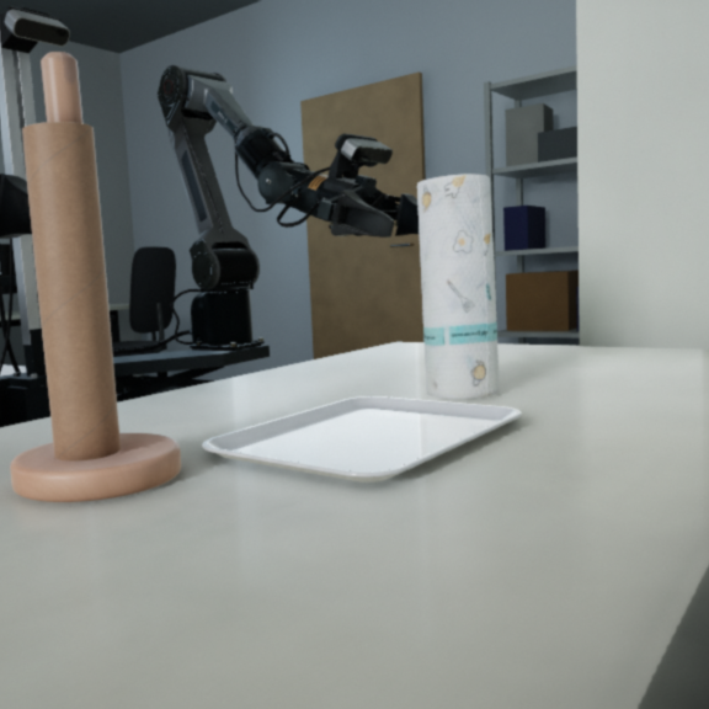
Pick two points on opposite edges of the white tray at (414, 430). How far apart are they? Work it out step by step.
Physical span: about 22.4 cm
Edge pixels: (209, 439), (473, 439)
Span in pixels = 473 - 209 = 264 px
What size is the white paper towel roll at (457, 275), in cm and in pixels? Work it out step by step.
Physical span: about 24.8 cm
Edge pixels: (453, 174), (463, 398)
Span in pixels = sqrt((463 - 453)^2 + (398 - 174)^2) = 224 px
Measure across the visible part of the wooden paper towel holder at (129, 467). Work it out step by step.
Physical span: about 12.4 cm
Edge pixels: (11, 479), (180, 457)
Span in pixels = sqrt((180 - 11)^2 + (479 - 457)^2) = 170 px
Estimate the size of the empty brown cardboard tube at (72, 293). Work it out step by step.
Physical span: about 24.4 cm
Edge pixels: (57, 122), (87, 460)
Span in pixels = sqrt((87 - 57)^2 + (460 - 122)^2) = 339 px
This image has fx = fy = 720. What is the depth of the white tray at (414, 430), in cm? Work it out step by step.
Distance = focal length * physical span / span in pixels = 720 * 22.4 / 264 = 61.1 cm
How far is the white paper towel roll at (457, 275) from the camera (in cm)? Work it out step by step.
Distance = focal length * physical span / span in pixels = 720 * 24.8 / 224 = 79.7 cm
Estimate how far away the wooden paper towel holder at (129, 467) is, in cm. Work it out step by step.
Distance = focal length * physical span / span in pixels = 720 * 12.4 / 170 = 52.5 cm
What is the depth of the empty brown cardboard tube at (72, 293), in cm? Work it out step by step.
Distance = focal length * physical span / span in pixels = 720 * 24.4 / 339 = 51.8 cm
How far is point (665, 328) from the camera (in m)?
1.14
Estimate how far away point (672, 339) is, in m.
1.14
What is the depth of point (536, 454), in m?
0.57
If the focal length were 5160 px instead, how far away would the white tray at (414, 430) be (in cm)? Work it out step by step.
Distance = focal length * physical span / span in pixels = 5160 * 22.4 / 264 = 437.8 cm
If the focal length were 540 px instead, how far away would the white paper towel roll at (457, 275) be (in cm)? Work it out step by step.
Distance = focal length * physical span / span in pixels = 540 * 24.8 / 224 = 59.8 cm
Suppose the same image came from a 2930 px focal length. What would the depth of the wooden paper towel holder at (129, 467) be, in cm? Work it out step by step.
Distance = focal length * physical span / span in pixels = 2930 * 12.4 / 170 = 213.7 cm
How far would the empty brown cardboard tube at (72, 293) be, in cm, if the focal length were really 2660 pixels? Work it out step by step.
Distance = focal length * physical span / span in pixels = 2660 * 24.4 / 339 = 191.5 cm
